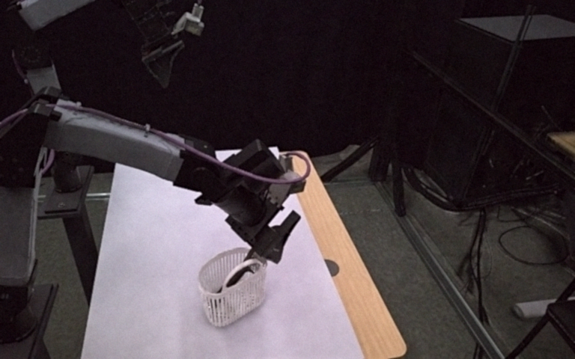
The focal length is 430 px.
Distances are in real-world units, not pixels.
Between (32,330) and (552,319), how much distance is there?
1249 mm

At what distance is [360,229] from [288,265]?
1187 mm

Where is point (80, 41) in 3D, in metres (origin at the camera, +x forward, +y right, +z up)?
(1.853, -0.897, 0.599)

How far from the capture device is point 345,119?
2.387m

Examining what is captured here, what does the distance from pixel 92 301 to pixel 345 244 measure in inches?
22.78

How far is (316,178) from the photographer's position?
51.65 inches

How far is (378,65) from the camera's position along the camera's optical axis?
2321 millimetres

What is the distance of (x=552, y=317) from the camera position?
3.815 feet

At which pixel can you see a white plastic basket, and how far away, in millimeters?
[216,321], 806 millimeters

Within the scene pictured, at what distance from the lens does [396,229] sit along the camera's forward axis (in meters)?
2.102

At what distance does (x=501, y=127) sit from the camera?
1.417m

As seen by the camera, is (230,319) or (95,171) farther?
(95,171)

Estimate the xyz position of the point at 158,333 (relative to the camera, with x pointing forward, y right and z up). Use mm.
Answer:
(793, -240, -287)

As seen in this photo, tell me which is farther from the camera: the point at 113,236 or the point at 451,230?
the point at 451,230

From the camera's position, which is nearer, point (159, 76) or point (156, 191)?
point (159, 76)

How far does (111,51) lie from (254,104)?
0.692 meters

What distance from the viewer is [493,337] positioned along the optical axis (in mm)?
1593

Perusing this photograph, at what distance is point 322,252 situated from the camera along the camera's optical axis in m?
1.033
